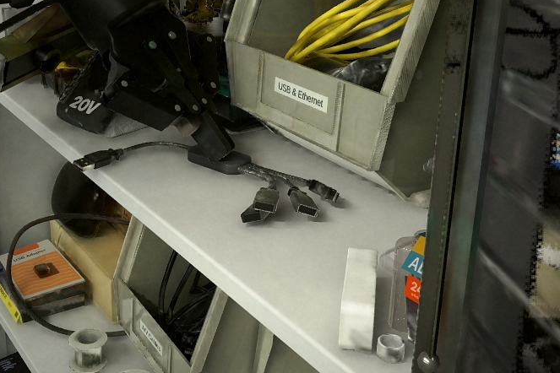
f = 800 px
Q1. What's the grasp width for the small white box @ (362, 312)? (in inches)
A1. 0.6

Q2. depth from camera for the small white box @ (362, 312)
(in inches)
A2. 15.6

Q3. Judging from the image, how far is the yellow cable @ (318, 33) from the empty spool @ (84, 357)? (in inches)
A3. 19.8

